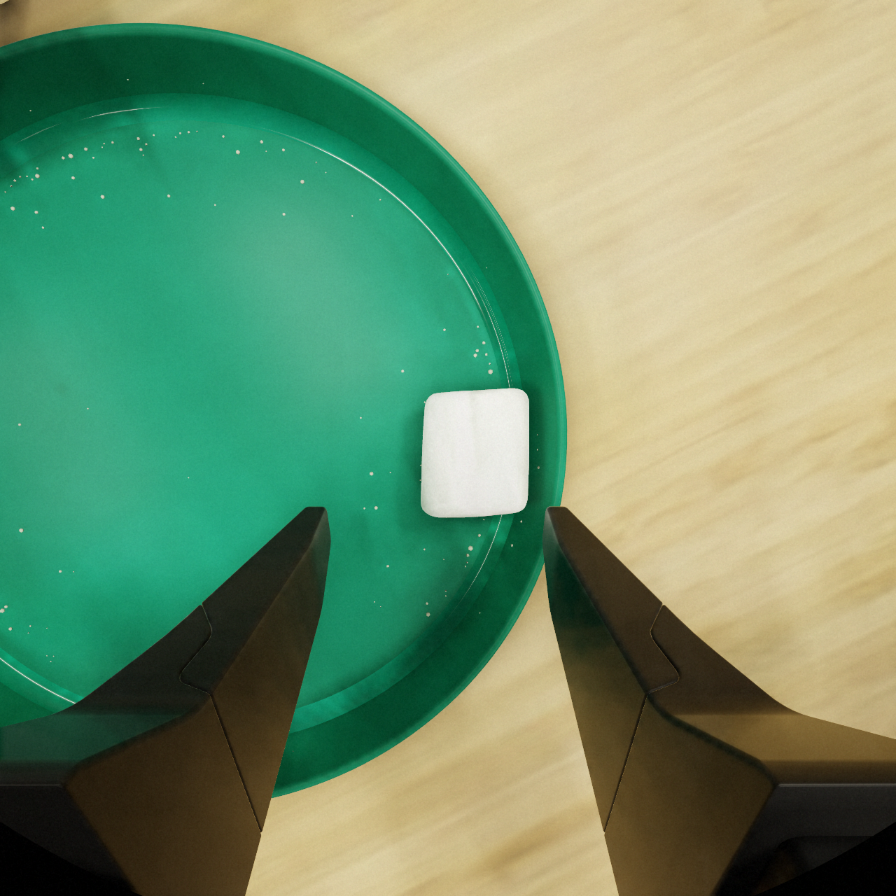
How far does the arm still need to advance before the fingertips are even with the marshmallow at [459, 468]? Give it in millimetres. The marshmallow at [459, 468] is 14 mm ahead.
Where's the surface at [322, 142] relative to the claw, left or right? Left!
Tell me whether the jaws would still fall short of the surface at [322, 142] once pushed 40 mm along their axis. Yes
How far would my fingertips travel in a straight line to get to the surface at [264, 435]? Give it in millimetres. Close to 57 mm.
